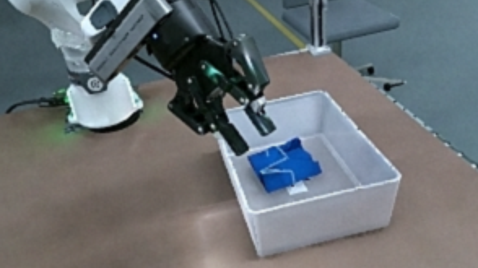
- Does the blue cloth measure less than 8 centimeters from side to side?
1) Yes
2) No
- 2
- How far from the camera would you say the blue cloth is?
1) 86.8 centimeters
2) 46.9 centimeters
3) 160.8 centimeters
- 1
